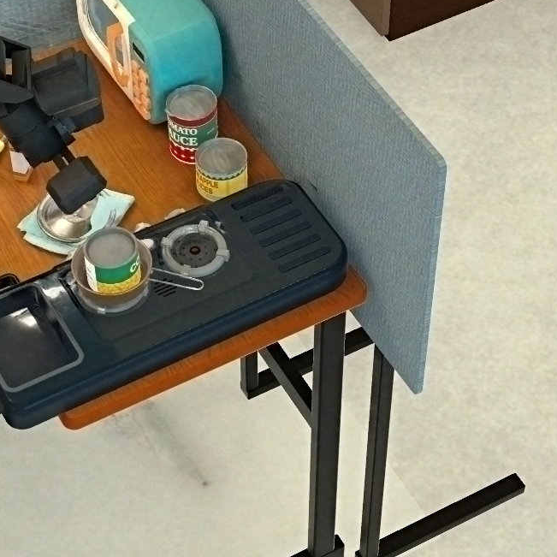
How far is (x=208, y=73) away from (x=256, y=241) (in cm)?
27.3

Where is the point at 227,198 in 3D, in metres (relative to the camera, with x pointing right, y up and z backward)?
(-0.065, 0.100, -2.272)

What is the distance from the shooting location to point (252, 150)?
93.85 inches

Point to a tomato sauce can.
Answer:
[186,128]

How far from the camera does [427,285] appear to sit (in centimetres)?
210.5

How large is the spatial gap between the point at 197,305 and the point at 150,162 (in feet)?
0.942

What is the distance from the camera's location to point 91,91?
199.2 cm

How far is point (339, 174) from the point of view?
2210mm

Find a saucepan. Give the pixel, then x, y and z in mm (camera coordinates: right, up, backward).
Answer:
[124,296], at (-183, -21, -2138)

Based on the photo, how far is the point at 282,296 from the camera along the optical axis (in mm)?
2183

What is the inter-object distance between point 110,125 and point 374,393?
0.505 meters

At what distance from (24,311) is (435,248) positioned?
1.690 ft

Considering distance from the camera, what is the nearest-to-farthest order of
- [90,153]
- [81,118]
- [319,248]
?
1. [81,118]
2. [319,248]
3. [90,153]

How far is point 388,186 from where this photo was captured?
2.091m

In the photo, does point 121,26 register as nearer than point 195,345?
No

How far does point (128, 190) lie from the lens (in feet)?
7.670

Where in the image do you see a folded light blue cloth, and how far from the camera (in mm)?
[121,201], 2303 mm

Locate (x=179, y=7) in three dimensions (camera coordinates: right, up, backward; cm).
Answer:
(-12.9, 35.2, -233.6)

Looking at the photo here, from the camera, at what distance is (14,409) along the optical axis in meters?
2.072

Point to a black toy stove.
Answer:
[59, 364]

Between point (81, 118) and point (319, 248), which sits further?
point (319, 248)
